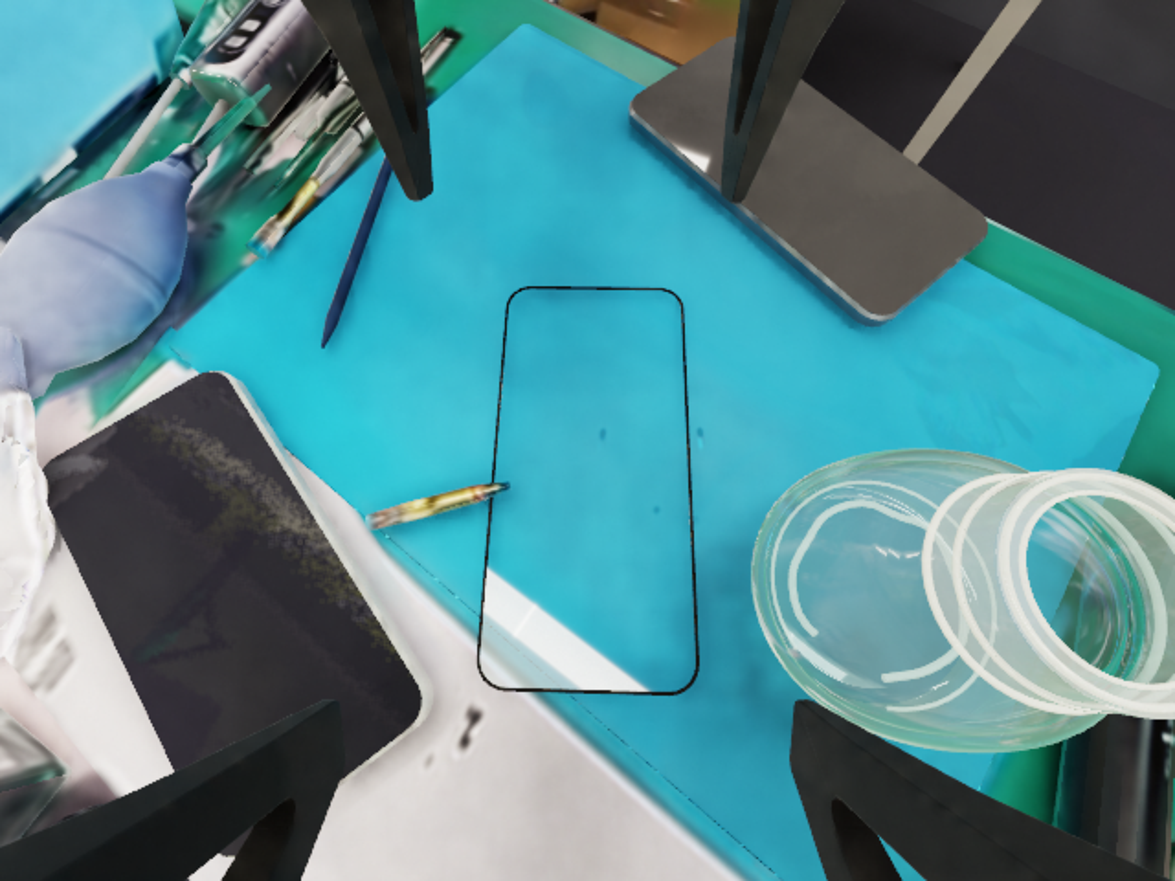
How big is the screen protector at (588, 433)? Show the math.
Actual size ~ 14.8 cm
Edges: (588, 286), (588, 693)
Size in pixels = 693 - 286 = 407 px
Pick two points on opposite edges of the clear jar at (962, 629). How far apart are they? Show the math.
Actual size ~ 6.6 cm
Edges: (962, 451), (962, 752)
Size in pixels = 752 - 451 = 301 px
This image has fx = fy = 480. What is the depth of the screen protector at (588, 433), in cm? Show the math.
Depth = focal length * actual size / size in pixels = 480 * 14.8 / 407 = 17.5 cm
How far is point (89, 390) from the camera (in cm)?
19.0
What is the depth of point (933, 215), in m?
0.196
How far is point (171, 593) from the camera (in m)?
0.155
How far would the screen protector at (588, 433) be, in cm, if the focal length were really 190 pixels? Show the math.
Depth = focal length * actual size / size in pixels = 190 * 14.8 / 407 = 6.9 cm
